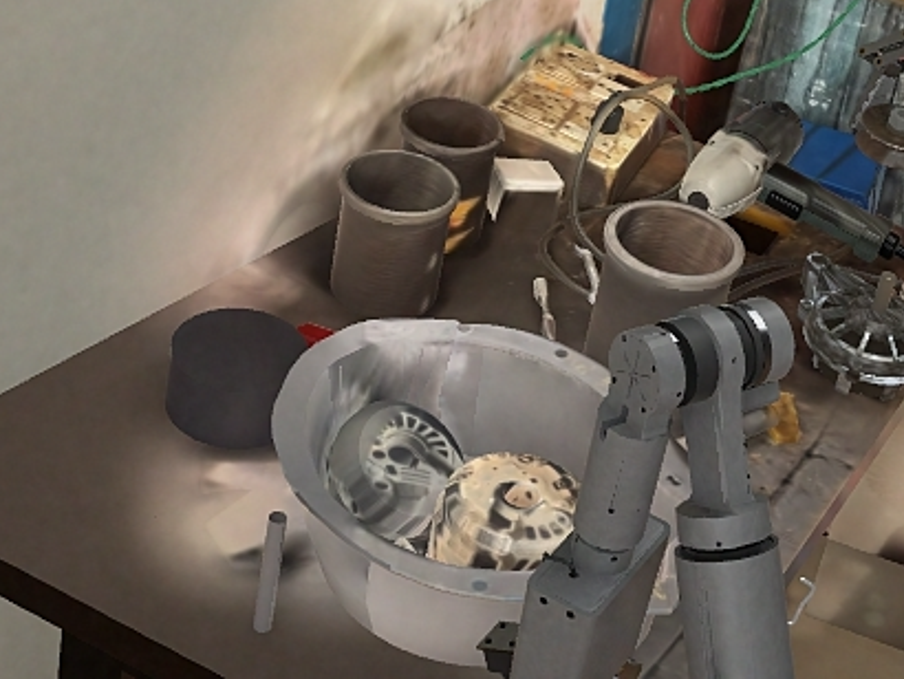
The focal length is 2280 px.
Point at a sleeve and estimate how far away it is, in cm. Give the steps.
Location: (406, 241)
Endpoints: (337, 229), (447, 240)
Span in the image = √((447 − 337)² + (240 − 229)²) = 111 px
True span ≈ 10.0 cm
Distance from the camera = focal length × true span / span in the image = 2280 × 10.0 / 111 = 205.4 cm
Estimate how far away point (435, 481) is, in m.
1.743
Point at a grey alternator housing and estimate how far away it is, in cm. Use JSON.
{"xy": [861, 345], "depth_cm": 208.6}
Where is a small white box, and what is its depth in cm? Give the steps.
Location: (532, 190)
Endpoints: (523, 228), (527, 158)
Span in the image = √((527 − 523)² + (228 − 158)²) = 70 px
True span ≈ 7.3 cm
Distance from the camera = focal length × true span / span in the image = 2280 × 7.3 / 70 = 237.8 cm
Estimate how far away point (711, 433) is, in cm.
120.0
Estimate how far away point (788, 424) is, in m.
2.061
